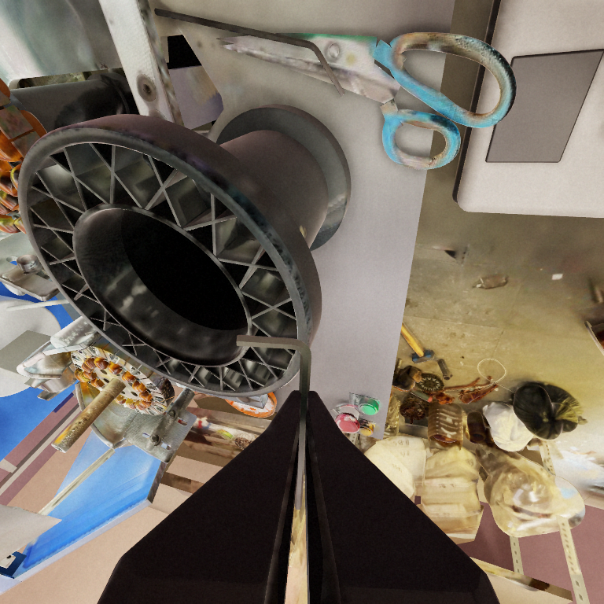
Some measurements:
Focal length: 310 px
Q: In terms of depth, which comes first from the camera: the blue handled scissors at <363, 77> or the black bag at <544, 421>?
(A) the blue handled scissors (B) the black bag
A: (A) the blue handled scissors
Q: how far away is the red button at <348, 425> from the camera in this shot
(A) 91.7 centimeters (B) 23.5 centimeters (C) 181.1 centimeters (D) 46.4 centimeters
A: (D) 46.4 centimeters
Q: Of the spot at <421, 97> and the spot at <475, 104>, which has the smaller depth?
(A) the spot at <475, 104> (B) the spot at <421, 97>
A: (B) the spot at <421, 97>
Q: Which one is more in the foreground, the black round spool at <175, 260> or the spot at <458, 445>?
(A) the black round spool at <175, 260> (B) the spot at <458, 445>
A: (A) the black round spool at <175, 260>
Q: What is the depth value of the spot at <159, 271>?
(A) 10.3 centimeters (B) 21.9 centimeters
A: (B) 21.9 centimeters
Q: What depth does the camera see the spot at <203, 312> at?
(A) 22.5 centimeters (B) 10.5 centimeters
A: (A) 22.5 centimeters
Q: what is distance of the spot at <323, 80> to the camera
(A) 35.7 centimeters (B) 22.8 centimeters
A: (B) 22.8 centimeters
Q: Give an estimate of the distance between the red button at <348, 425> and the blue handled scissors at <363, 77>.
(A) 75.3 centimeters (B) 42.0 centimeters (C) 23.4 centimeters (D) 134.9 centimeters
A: (B) 42.0 centimeters
